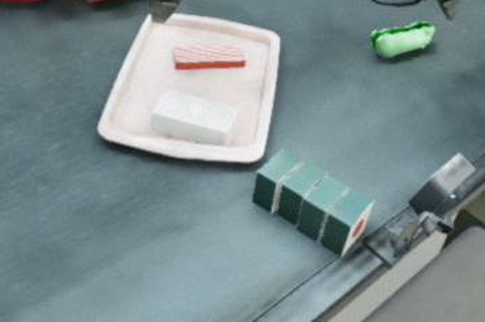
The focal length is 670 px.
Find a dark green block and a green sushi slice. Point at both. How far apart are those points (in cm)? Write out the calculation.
Dark green block: at (335, 231), depth ~ 52.5 cm
Green sushi slice: at (293, 193), depth ~ 53.4 cm
Offset in the image plane ~ 4.4 cm
Depth offset = 53.4 - 52.5 = 0.9 cm
Straight-line distance = sqrt(offset in the image plane**2 + depth offset**2) = sqrt(4.4**2 + 0.9**2) = 4.5 cm
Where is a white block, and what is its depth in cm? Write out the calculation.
Location: (178, 118)
Edges: (154, 107), (234, 130)
Apparent size = sqrt((234 - 154)**2 + (130 - 107)**2) = 83 px
True size ~ 7.4 cm
Distance = focal length * true size / apparent size = 670 * 7.4 / 83 = 59.7 cm
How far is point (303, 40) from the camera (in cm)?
77.2
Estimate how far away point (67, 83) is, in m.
0.641
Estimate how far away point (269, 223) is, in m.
0.552
